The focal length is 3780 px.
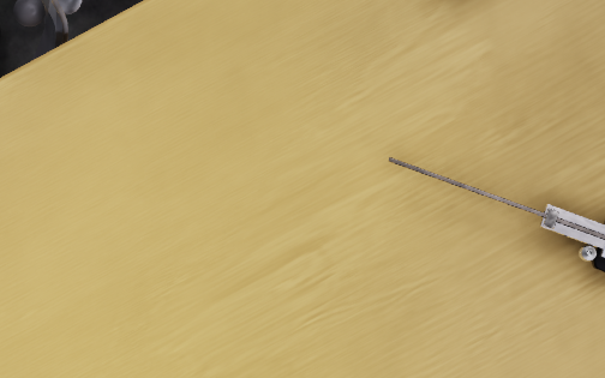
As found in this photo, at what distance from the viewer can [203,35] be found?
2554mm

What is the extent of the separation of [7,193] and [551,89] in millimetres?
381

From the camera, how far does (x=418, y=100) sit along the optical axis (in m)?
2.578

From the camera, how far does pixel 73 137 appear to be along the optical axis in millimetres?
2535

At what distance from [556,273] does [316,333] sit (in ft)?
0.564

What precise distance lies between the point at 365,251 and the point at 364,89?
0.362 feet

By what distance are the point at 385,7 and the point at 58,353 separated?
32.5 cm

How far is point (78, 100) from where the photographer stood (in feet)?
8.323

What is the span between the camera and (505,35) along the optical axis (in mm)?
2591

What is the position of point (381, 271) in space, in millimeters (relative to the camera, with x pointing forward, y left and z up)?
(2566, -53, -56)

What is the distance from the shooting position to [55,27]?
8.332 ft

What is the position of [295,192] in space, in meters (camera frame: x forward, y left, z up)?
(2.559, 0.004, -0.002)

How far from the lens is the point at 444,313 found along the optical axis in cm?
257.2

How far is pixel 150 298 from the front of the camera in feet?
8.326

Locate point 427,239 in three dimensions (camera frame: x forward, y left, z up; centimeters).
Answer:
(257.3, -8.5, -3.4)

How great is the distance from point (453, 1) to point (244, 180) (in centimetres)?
19.1

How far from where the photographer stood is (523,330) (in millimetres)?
2581

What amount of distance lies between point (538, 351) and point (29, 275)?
13.86 inches
